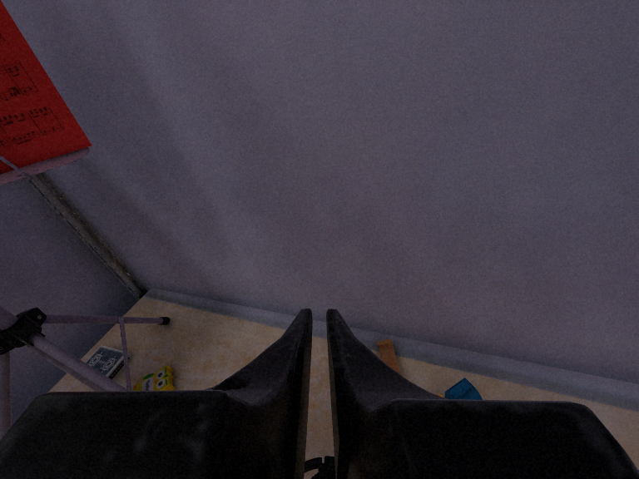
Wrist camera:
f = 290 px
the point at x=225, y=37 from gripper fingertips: 31 centimeters
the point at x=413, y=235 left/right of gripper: Right
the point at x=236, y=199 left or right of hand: Left
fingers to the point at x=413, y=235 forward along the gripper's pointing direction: 21 centimeters
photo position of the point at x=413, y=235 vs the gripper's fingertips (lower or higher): Higher
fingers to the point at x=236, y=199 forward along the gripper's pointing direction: 31 centimeters
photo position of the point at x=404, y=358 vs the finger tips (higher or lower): Lower
